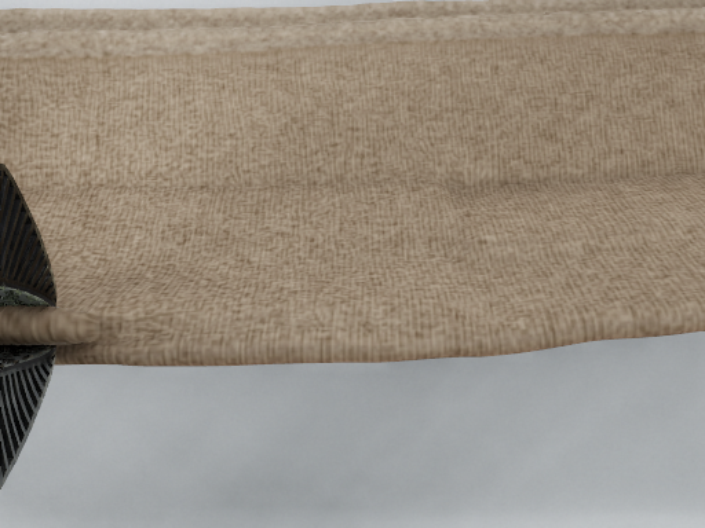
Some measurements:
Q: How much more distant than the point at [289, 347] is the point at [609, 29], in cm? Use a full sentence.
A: The depth of the point at [609, 29] exceeds that of the point at [289, 347] by 7.7 centimetres.
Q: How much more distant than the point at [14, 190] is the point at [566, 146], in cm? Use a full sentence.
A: The depth of the point at [566, 146] exceeds that of the point at [14, 190] by 10.2 centimetres.
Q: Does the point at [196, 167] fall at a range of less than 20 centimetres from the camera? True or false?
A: false
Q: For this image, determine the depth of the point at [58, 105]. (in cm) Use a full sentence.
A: Relative to the camera, the point at [58, 105] sits at a depth of 26.9 centimetres.
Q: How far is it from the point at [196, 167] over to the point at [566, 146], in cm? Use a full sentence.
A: The distance separating the point at [196, 167] and the point at [566, 146] is roughly 13.8 centimetres.
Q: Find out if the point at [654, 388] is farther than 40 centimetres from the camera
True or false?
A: false
